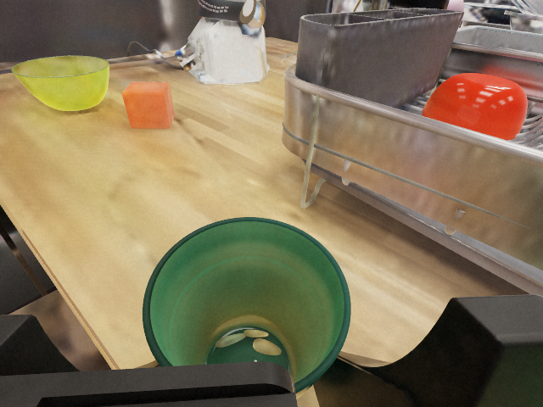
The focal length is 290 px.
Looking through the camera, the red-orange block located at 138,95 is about 15 in away.
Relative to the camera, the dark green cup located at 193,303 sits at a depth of 6 in.
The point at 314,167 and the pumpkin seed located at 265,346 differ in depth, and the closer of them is the pumpkin seed located at 265,346.
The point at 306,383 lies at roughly 3 in from the camera.
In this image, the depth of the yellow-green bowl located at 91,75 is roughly 16 in.
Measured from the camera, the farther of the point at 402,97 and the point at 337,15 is the point at 402,97.
